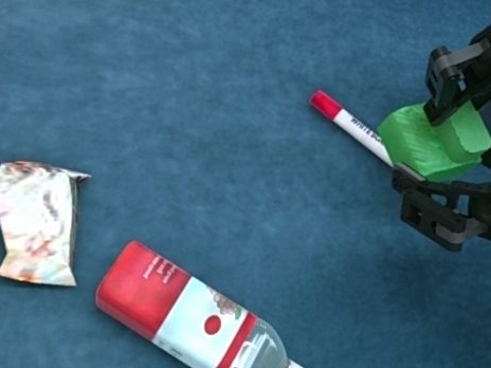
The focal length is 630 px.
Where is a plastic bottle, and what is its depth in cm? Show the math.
Location: (168, 324)
Opposite edges: (175, 356), (217, 292)
Span in the image = sqrt((217 - 175)^2 + (356 - 292)^2) = 77 px
Actual span ≈ 6.6 cm
Distance from the camera = focal length * actual span / span in the image = 630 * 6.6 / 77 = 54.0 cm
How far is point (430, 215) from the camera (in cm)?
46.3
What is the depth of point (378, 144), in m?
0.663
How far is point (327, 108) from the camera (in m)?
0.671
